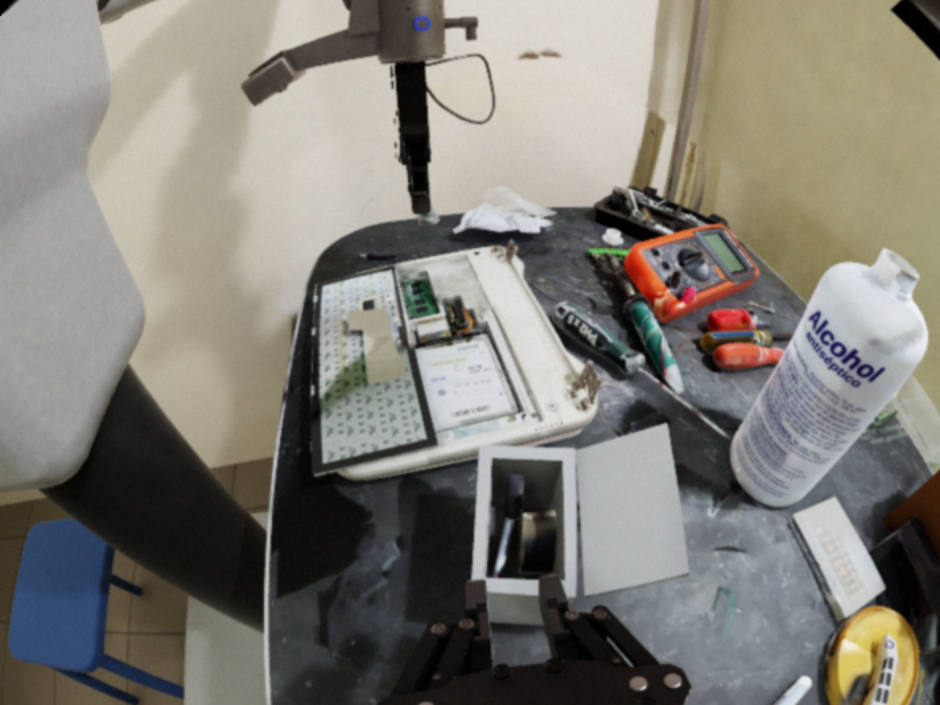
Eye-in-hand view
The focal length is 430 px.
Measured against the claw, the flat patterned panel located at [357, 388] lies left.
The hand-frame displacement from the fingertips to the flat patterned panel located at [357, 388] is 10.8 cm left, 4.3 cm up and 19.9 cm forward.
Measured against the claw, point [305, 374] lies left.
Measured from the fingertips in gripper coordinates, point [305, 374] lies 17.6 cm left, 4.6 cm up and 25.9 cm forward.
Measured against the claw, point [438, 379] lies left.
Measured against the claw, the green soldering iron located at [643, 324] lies right.
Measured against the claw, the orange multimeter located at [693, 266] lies right.
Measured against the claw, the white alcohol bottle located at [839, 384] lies right.
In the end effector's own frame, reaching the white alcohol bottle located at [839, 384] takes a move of 20.5 cm right, 7.9 cm up and 4.5 cm forward.
